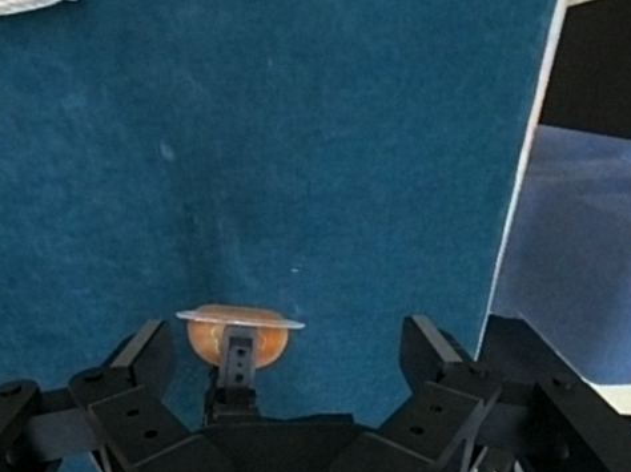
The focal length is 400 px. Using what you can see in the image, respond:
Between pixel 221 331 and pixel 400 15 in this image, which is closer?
pixel 221 331

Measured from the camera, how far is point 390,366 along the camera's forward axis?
0.505m

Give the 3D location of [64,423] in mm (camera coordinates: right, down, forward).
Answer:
(-64, 48, 86)

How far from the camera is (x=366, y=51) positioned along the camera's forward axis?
15.87 inches

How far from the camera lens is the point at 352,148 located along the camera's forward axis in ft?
1.392

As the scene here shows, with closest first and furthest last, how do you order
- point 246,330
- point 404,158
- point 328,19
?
point 246,330, point 328,19, point 404,158

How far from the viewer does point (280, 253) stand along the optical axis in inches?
17.71

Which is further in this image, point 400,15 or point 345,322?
point 345,322

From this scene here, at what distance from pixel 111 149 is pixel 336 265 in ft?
0.841

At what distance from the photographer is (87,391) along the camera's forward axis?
0.086 m

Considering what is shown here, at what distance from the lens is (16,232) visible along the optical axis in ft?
1.389

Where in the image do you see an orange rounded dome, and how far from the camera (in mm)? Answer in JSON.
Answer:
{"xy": [207, 342], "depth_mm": 245}

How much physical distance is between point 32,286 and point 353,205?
380mm

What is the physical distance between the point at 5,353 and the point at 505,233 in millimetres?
627

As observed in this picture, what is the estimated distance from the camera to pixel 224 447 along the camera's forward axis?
6.9 cm

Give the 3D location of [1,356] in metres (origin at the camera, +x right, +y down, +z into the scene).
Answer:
(-0.414, 0.165, 0.465)

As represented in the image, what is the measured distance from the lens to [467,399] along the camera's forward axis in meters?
0.079

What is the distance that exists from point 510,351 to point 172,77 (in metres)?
0.684
